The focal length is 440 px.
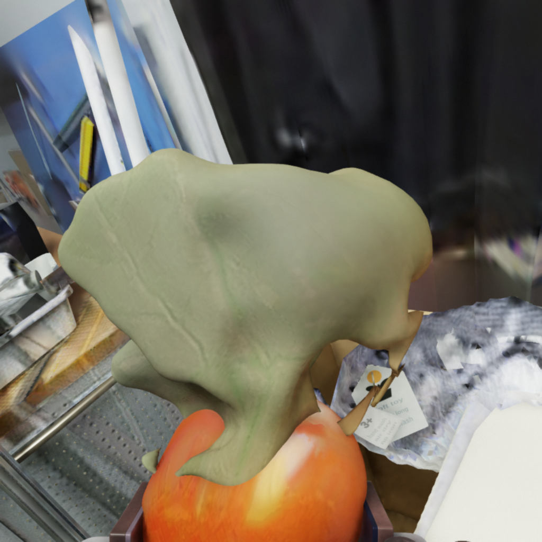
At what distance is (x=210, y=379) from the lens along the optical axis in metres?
0.139

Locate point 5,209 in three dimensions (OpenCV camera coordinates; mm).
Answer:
(-730, -168, 1200)

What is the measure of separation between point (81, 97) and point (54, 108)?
25.3 cm

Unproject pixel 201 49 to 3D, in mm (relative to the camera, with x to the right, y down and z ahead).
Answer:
(-86, -275, 542)

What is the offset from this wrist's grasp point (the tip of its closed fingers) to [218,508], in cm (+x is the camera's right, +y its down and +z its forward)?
(-1.1, -1.9, -5.1)

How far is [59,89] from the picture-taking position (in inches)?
46.56

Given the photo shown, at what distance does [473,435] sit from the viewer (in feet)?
0.716

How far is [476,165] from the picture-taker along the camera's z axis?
42.1cm

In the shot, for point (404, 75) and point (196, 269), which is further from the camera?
point (404, 75)

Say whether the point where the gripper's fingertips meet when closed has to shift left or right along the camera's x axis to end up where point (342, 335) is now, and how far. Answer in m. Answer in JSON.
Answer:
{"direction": "right", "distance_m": 0.030}

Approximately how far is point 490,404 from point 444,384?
0.078ft

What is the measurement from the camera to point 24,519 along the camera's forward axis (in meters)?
0.847

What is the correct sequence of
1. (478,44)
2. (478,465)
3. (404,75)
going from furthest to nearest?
(404,75)
(478,44)
(478,465)

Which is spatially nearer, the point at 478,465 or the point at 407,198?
the point at 407,198

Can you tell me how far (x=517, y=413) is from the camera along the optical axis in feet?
0.713

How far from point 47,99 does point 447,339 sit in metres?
1.408

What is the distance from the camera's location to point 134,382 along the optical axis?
17.6 centimetres

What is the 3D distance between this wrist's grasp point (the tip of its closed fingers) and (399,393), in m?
0.085

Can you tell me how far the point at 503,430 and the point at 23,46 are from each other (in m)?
1.419

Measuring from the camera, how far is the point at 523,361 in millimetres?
219

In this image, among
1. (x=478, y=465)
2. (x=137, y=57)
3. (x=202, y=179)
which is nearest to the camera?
(x=202, y=179)

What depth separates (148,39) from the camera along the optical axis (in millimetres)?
864

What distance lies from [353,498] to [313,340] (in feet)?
0.195

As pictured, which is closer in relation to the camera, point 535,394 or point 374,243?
point 374,243

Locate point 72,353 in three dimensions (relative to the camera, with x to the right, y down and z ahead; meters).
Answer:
(-0.393, 0.164, 0.864)

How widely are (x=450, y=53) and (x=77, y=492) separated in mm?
1009

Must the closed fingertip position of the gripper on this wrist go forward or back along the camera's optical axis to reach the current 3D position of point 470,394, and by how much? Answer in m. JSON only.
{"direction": "forward", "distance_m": 0.042}
